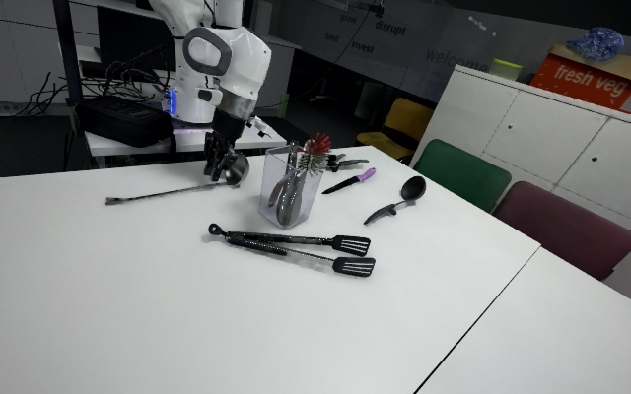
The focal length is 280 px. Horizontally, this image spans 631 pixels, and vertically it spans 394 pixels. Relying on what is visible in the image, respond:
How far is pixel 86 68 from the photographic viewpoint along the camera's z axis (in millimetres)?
1095

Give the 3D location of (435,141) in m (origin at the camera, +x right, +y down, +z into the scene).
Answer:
(0.697, -0.324, 1.646)

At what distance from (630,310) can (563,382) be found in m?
0.441

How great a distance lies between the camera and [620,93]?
4.433 feet

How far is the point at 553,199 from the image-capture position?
1276 millimetres

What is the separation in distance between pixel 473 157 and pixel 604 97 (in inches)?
25.61

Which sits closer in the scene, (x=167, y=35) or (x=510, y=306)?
(x=510, y=306)

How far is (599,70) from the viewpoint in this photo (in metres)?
1.404

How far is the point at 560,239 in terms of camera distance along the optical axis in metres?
1.282

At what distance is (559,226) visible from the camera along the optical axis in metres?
1.274

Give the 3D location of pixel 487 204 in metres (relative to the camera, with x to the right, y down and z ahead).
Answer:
(0.904, 0.039, 1.487)

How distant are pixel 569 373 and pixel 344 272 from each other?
43.8 centimetres

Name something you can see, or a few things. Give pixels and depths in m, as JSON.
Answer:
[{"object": "silver metal ladle", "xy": [231, 175], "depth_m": 0.786}, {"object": "black serving spoon", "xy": [411, 191], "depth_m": 0.968}, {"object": "black case", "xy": [155, 124], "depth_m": 0.770}, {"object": "brush", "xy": [318, 150], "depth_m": 0.527}]

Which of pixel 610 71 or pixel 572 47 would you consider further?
pixel 572 47

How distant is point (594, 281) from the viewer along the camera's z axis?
80.2cm

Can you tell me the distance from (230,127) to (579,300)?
3.127ft

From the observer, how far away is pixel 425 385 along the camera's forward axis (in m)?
0.428

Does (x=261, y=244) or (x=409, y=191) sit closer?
(x=261, y=244)
